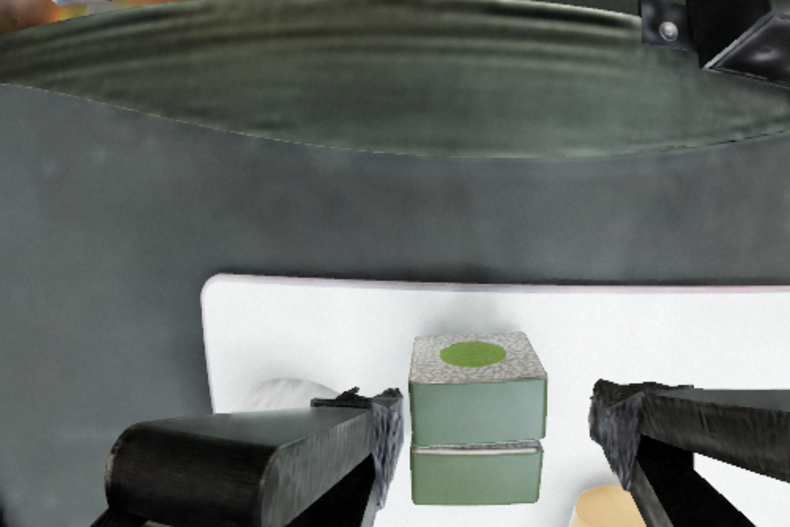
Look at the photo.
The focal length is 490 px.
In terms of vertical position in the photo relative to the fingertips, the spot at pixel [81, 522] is further down.
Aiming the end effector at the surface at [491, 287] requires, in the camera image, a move up.
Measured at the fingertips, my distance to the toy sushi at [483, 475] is 3.0 cm.
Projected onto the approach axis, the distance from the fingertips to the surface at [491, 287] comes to 4.5 cm.
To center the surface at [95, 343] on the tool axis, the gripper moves 16.2 cm to the left and 1.1 cm down.
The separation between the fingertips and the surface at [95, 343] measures 16.9 cm.
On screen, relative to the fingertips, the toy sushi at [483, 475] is lower.
